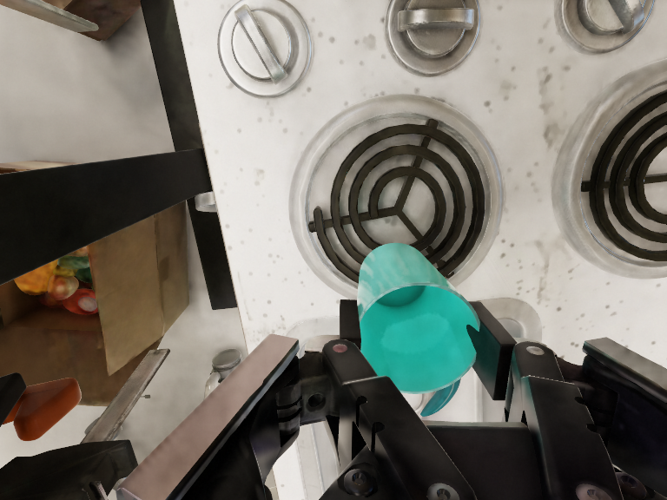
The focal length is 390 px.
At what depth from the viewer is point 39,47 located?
727 mm

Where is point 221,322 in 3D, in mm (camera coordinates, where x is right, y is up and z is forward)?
(-257, -167, 892)

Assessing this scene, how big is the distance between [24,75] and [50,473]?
0.824 metres

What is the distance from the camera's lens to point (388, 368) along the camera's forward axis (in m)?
0.164

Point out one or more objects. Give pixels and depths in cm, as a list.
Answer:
- stove knob (249,42): 21.1 cm
- hob knob (432,25): 20.5 cm

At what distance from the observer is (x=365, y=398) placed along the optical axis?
0.293 ft

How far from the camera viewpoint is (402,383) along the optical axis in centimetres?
15.8

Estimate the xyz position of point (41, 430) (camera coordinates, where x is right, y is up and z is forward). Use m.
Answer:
(-0.214, -0.132, 0.283)

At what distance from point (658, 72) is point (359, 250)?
0.195m

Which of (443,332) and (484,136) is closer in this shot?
(443,332)

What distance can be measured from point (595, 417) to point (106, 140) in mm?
891

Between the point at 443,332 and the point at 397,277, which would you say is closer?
the point at 397,277

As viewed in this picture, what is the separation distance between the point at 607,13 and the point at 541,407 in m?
0.225

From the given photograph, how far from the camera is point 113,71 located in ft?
2.426

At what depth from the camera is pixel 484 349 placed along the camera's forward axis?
0.140 meters

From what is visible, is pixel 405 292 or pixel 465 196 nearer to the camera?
pixel 405 292

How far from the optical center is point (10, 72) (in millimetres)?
740

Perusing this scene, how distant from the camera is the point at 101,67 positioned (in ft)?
2.419
